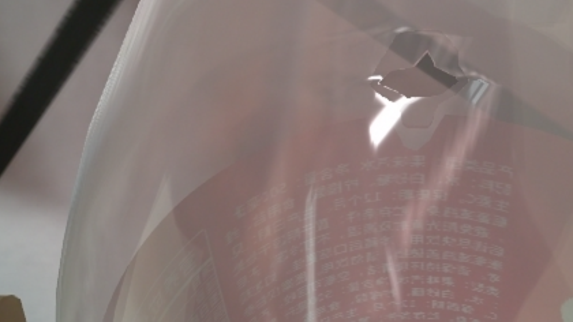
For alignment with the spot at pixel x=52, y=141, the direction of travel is left.
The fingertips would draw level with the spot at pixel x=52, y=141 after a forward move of 1.4cm.
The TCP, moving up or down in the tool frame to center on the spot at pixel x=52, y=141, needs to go 1.9cm up.
